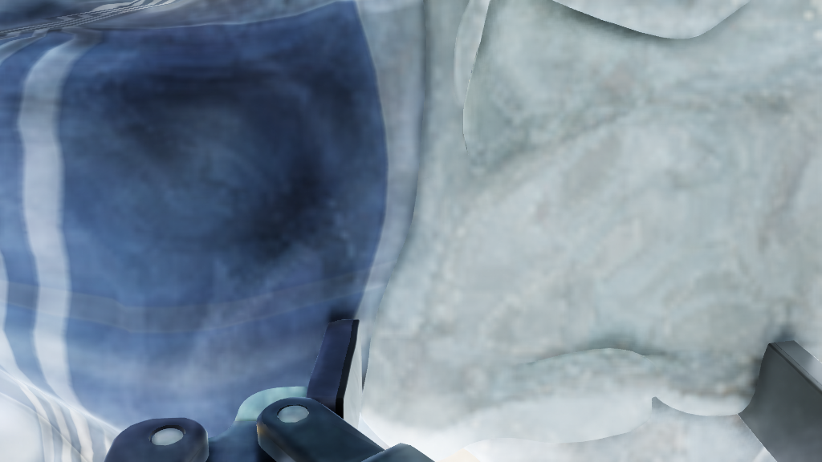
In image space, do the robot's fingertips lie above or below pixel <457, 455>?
above
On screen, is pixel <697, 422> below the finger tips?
yes
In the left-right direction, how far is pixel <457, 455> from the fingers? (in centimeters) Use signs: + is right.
-1.5
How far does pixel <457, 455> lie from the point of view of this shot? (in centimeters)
23.5
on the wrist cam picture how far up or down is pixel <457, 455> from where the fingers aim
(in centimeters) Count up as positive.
-6.7
